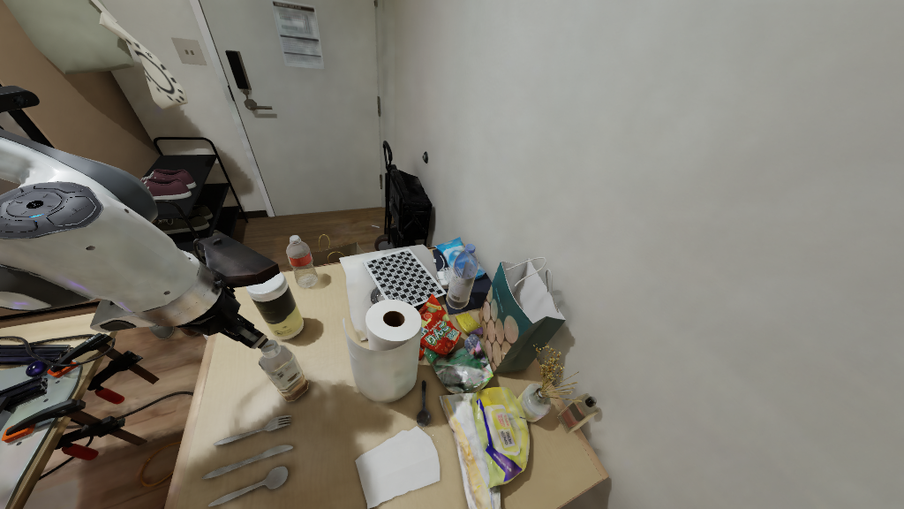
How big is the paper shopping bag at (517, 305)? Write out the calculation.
Real span ≈ 29.4 cm
Endpoints: (507, 262), (532, 361)
Apparent span = √((532 - 507)² + (361 - 262)²) = 102 px
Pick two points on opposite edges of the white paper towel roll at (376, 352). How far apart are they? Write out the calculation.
Real span ≈ 16.2 cm
Endpoints: (349, 358), (420, 344)
Apparent span = √((420 - 349)² + (358 - 344)²) = 72 px
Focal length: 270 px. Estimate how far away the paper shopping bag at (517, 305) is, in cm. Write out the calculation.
Depth = focal length · real span / apparent span = 270 · 29.4 / 102 = 77.8 cm
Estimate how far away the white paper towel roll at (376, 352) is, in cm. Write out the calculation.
Depth = focal length · real span / apparent span = 270 · 16.2 / 72 = 60.8 cm
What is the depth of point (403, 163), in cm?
214.6
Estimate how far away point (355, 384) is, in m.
0.73
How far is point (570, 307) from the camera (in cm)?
71.4
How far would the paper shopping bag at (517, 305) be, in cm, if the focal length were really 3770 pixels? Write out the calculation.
Depth = focal length · real span / apparent span = 3770 · 29.4 / 102 = 1086.6 cm
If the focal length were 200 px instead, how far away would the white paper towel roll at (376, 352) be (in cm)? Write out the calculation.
Depth = focal length · real span / apparent span = 200 · 16.2 / 72 = 45.0 cm
